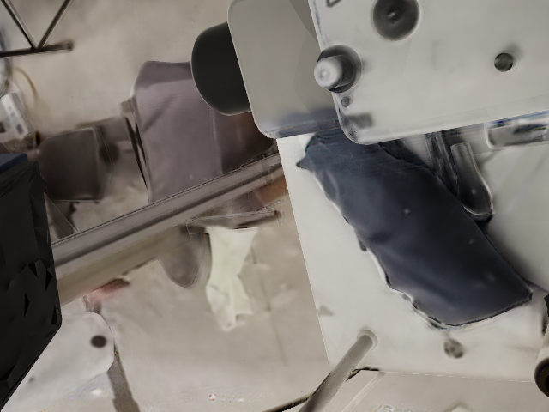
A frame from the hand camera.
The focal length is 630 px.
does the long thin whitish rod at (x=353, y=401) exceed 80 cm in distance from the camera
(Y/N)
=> N
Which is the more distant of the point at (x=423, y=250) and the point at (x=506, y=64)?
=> the point at (x=423, y=250)
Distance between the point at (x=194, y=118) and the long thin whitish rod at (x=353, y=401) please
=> roughly 87.7 cm
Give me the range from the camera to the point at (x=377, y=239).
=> roughly 58.1 cm
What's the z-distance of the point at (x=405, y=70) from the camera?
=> roughly 34.5 cm
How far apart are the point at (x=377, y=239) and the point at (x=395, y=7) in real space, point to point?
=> roughly 28.4 cm
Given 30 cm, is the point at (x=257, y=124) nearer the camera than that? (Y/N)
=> N
